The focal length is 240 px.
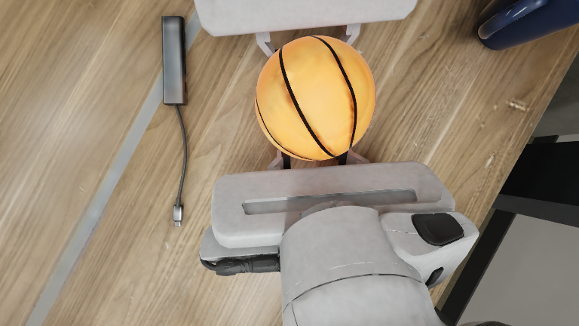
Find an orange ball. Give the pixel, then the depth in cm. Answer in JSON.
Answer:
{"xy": [320, 122], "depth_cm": 19.0}

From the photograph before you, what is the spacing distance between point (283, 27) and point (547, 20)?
0.903ft

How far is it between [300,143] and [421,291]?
0.13 meters

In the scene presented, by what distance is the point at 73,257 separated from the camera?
0.31 m

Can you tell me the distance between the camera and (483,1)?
32.3 cm

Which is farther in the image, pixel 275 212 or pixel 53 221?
pixel 53 221

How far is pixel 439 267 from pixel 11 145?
0.49 m

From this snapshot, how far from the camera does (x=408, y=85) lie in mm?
322

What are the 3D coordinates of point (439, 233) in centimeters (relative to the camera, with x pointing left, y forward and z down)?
(-9.3, 14.7, 4.4)

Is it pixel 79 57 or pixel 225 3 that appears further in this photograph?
pixel 79 57

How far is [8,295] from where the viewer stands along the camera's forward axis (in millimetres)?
310

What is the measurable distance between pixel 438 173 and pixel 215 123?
31.2cm

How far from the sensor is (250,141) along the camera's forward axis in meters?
0.32

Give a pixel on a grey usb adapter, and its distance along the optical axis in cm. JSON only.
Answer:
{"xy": [173, 38], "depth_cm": 30.0}

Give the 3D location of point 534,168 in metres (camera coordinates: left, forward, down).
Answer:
(-0.557, 0.535, 0.013)

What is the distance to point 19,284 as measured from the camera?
12.21 inches

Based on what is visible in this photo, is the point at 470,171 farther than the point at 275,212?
Yes

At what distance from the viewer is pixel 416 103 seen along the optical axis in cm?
32.2

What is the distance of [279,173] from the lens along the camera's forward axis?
218 mm
